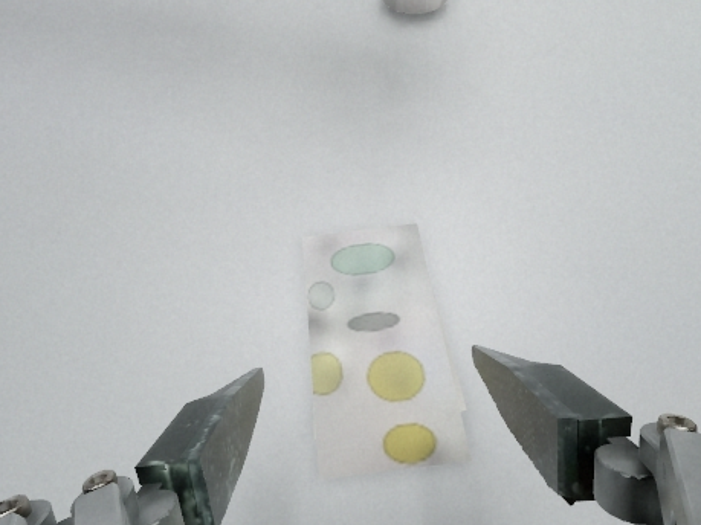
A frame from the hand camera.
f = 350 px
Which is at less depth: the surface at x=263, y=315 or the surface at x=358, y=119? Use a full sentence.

Out of the surface at x=263, y=315 and the surface at x=358, y=119, closest to the camera is the surface at x=263, y=315.

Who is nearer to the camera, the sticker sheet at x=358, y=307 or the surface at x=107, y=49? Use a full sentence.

Between the sticker sheet at x=358, y=307 and the surface at x=107, y=49, the one closer to the camera is the sticker sheet at x=358, y=307.

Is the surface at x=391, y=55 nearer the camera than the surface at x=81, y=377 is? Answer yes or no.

no

